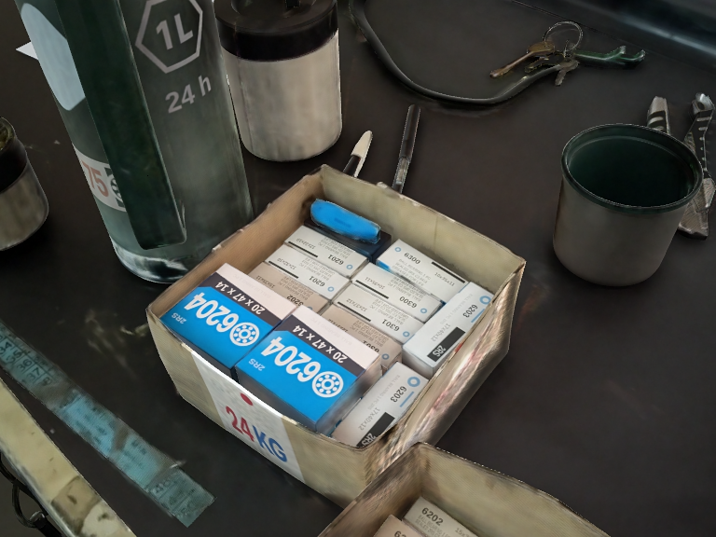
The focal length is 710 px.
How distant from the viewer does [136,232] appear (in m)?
0.36

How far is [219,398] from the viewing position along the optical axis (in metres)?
0.34

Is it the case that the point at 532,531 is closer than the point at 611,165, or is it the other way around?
the point at 532,531

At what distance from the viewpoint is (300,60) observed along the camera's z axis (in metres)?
0.47

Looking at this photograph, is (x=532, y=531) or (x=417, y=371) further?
(x=417, y=371)

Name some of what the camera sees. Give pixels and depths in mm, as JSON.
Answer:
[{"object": "small white carton", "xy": [386, 289], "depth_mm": 375}, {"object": "blue strip", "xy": [44, 381], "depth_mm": 399}, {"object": "steel cup", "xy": [629, 165], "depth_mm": 438}, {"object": "lidded container", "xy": [272, 130], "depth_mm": 503}, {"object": "cardboard box", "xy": [433, 231], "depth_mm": 380}]

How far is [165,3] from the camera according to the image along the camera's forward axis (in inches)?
12.79

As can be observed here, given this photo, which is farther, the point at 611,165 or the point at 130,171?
the point at 611,165

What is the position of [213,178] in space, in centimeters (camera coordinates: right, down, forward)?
(-8.3, -5.1, 40.3)

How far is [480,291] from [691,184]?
0.14m

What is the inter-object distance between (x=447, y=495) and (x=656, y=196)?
24.6 cm

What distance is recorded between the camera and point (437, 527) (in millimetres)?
297

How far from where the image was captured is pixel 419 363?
33.7 cm

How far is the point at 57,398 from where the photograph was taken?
1.282ft

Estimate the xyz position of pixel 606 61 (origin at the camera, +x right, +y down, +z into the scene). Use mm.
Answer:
(207, -173, 590)

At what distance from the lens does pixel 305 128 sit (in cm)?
50.5

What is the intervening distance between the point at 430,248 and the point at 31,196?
263 mm
